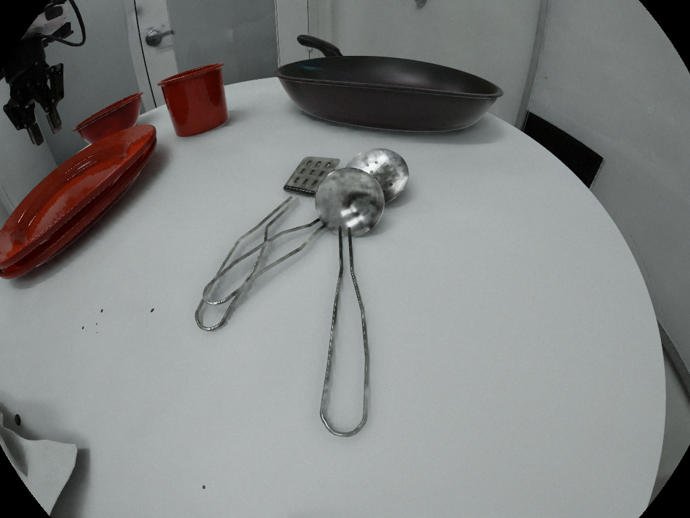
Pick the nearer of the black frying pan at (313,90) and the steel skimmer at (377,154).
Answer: the steel skimmer
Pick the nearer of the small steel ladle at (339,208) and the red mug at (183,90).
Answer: the small steel ladle
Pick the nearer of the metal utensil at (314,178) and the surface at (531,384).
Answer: the surface at (531,384)
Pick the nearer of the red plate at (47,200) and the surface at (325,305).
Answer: the surface at (325,305)
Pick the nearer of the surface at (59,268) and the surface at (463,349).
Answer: the surface at (463,349)
